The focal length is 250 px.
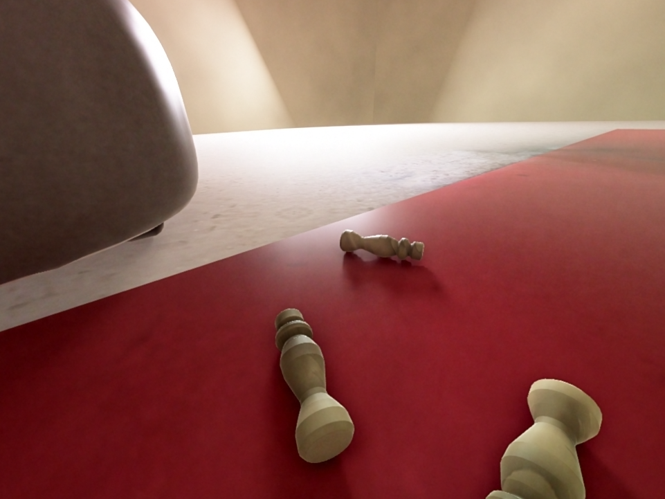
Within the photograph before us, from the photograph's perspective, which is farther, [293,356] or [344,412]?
[293,356]

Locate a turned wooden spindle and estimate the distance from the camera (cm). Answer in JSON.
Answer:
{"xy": [529, 477], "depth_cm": 8.0}

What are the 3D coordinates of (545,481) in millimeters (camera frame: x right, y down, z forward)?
(66, 73, 79)

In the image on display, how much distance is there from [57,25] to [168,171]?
10.6 cm

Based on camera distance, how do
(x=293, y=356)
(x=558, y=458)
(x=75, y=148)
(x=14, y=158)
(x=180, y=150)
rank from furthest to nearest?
(x=180, y=150), (x=75, y=148), (x=14, y=158), (x=293, y=356), (x=558, y=458)

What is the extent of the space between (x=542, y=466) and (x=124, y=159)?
0.291 meters

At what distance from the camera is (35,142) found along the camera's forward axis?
0.484 ft

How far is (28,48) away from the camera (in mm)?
141

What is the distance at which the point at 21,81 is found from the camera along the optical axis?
13.9 centimetres

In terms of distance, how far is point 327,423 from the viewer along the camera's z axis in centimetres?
9.2

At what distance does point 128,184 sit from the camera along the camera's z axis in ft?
0.649

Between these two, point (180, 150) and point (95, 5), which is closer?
point (95, 5)

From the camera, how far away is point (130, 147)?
0.195 meters

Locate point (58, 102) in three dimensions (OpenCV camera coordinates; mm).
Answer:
(-173, -92, 154)

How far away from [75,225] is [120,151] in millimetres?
63

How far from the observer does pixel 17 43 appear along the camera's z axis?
137 millimetres

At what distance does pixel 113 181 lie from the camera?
187 mm
